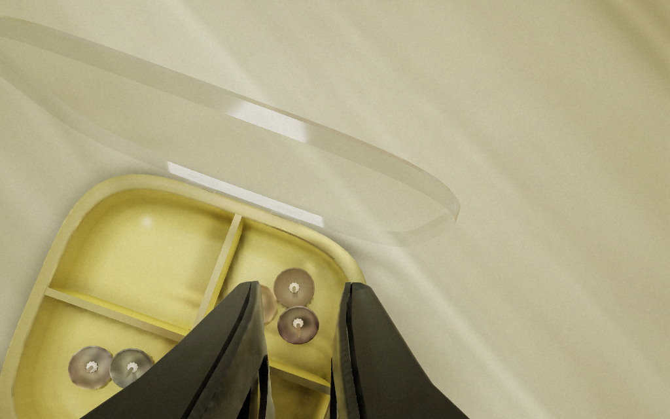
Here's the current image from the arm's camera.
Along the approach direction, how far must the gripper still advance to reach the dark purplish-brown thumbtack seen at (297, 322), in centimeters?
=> 4 cm
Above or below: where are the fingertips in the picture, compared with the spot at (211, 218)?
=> below
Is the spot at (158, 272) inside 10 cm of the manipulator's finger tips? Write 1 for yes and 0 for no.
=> 1
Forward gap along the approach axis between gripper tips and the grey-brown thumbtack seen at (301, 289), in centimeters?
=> 4 cm
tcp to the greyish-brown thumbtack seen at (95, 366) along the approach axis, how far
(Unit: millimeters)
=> 27 mm
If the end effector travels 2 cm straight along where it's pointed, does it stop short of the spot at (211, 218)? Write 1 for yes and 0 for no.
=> 1
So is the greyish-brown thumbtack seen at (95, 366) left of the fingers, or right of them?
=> left
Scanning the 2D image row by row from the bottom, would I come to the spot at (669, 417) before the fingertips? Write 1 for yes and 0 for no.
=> 1
